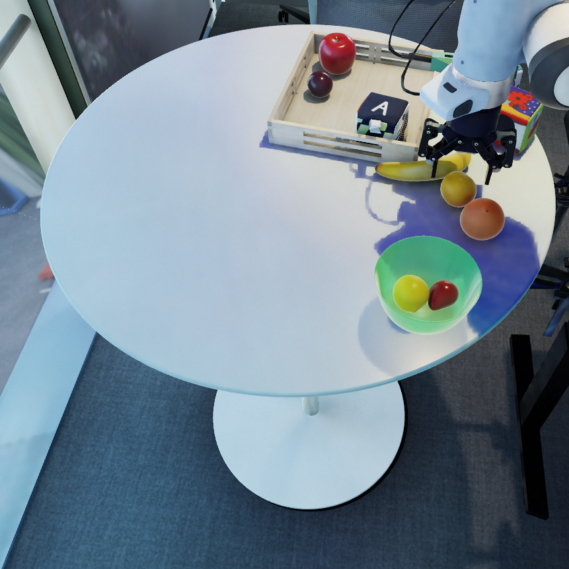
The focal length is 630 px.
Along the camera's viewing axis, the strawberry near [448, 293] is 3 feet out.
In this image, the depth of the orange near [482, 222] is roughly 3 feet.
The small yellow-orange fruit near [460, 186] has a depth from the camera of 3 feet.
